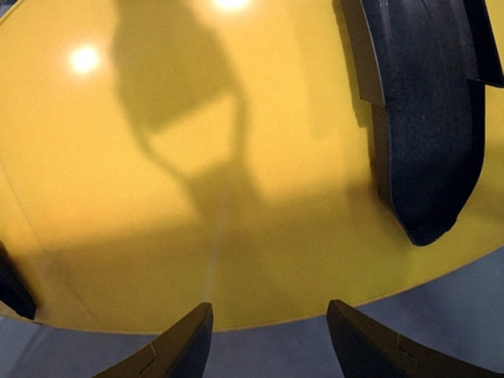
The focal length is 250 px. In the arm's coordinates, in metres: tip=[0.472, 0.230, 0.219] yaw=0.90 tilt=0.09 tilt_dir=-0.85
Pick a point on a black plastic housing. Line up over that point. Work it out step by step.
Black plastic housing: at (424, 48)
Going straight down, the gripper lands at: (263, 180)
Gap right in the image ≈ 0.142 m
Gap up in the image ≈ 0.131 m
Image right, in the arm's axes = (cos(yaw), sin(yaw)) = (cos(0.90), sin(0.90)) = (0.622, 0.783)
Image up, in the arm's axes = (-sin(yaw), cos(yaw)) = (-0.783, 0.622)
Move = gap right × image right + gap up × image up = 0.142 × (0.622, 0.783) + 0.131 × (-0.783, 0.622) = (-0.014, 0.193) m
New position = tip + move = (0.472, 0.230) + (-0.014, 0.193) = (0.458, 0.423) m
Distance to move = √((-0.014)² + 0.193²) = 0.194 m
Lined up before moving (within 0.02 m)? 0.194 ≥ 0.02, so no
